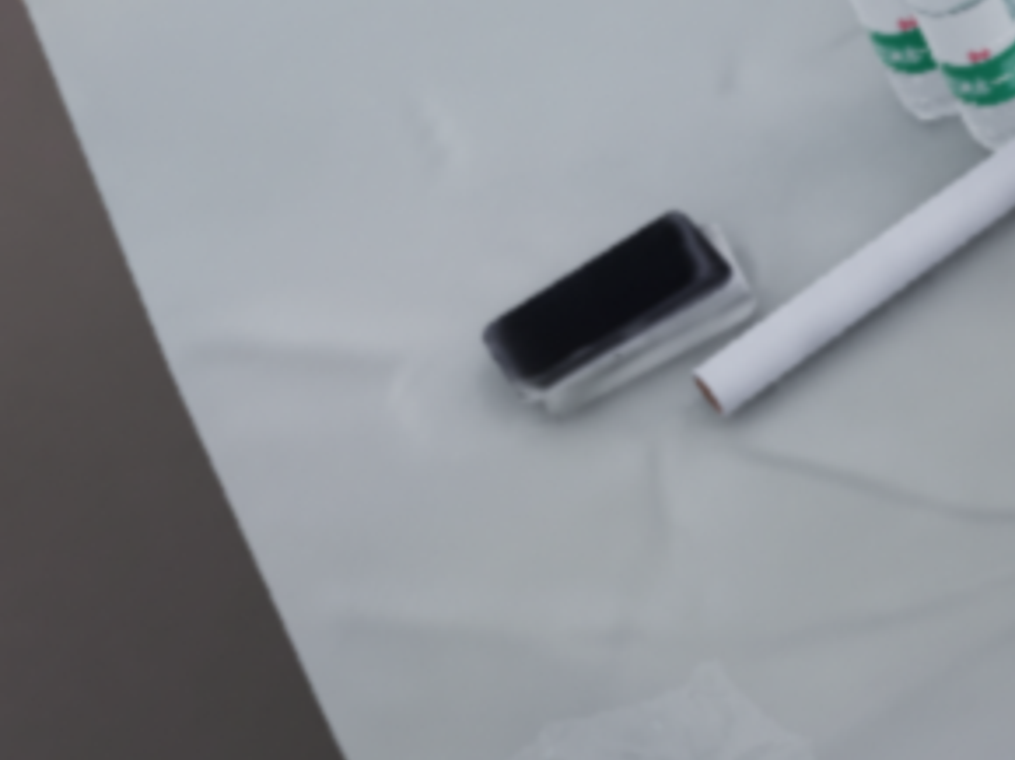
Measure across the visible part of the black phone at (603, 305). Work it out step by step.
Real span ≈ 15.6 cm
Opposite edges: (500, 368), (710, 241)
Span in pixels = √((710 − 500)² + (368 − 241)²) = 245 px
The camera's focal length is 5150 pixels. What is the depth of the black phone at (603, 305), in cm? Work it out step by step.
Depth = focal length × real span ÷ span in pixels = 5150 × 15.6 ÷ 245 = 327.9 cm
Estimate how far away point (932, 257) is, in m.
3.202
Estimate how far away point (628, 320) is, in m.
3.245
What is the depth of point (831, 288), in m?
3.189
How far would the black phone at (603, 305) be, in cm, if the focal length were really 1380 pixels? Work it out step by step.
Depth = focal length × real span ÷ span in pixels = 1380 × 15.6 ÷ 245 = 87.9 cm
